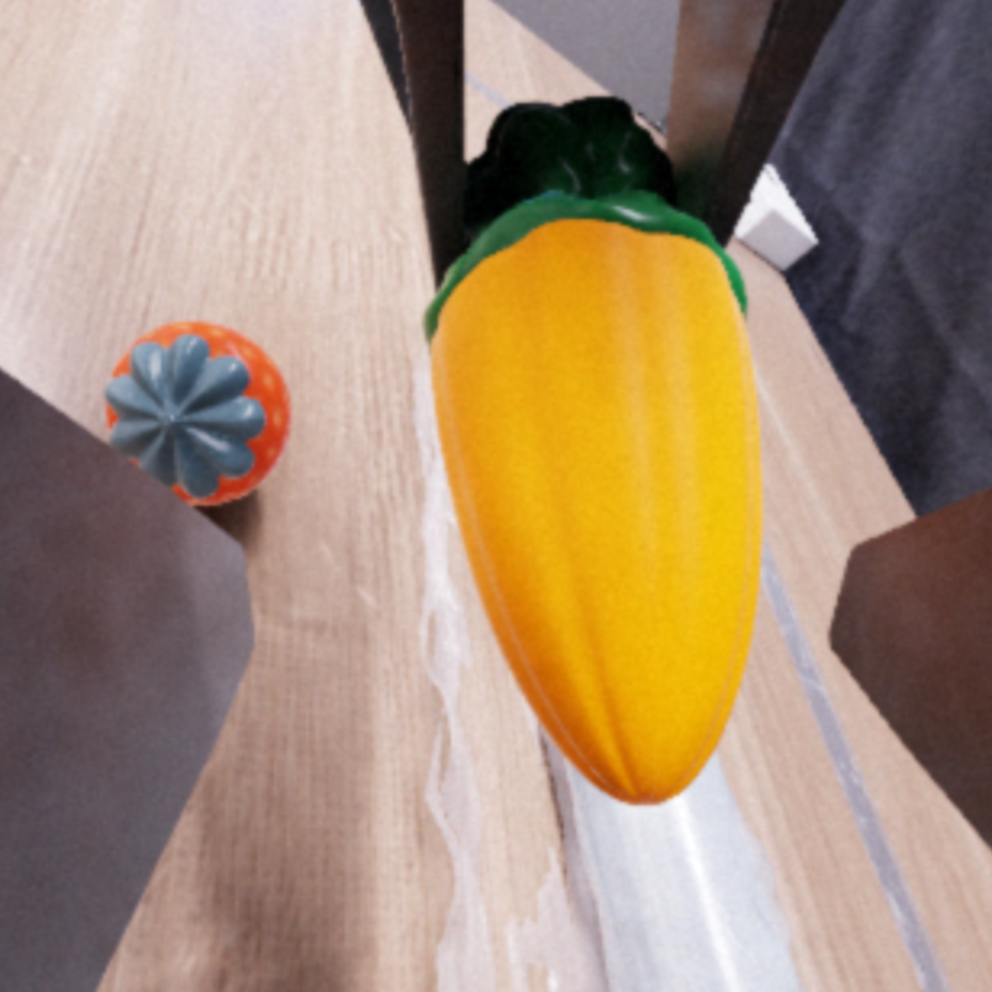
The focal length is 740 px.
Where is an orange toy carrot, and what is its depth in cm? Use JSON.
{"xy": [610, 632], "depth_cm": 6.2}
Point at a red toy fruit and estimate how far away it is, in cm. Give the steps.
Pixel: (217, 381)
Edge pixels: (126, 353), (277, 463)
Size in pixels = √((277 - 126)² + (463 - 353)²) = 187 px
Real size ≈ 4.4 cm
Depth = focal length · real size / size in pixels = 740 · 4.4 / 187 = 17.4 cm
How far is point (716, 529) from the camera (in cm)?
6.5
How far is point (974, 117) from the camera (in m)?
0.645
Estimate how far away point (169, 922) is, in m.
0.147
